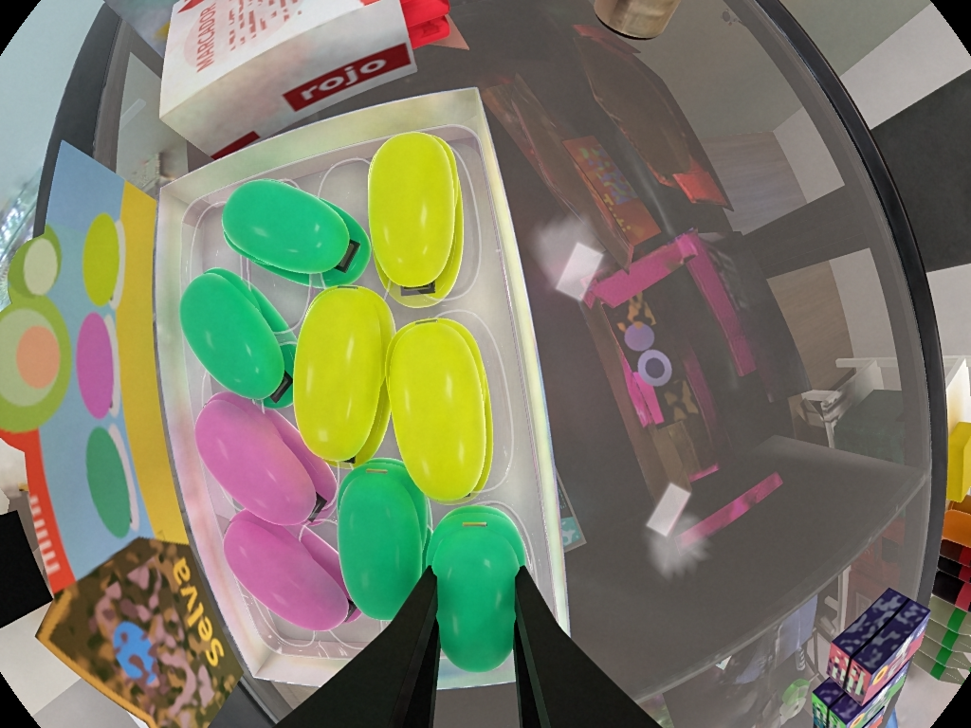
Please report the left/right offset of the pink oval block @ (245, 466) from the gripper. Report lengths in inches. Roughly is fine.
Approximately 3in to the left.
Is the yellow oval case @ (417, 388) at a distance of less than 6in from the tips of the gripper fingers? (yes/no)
Yes.
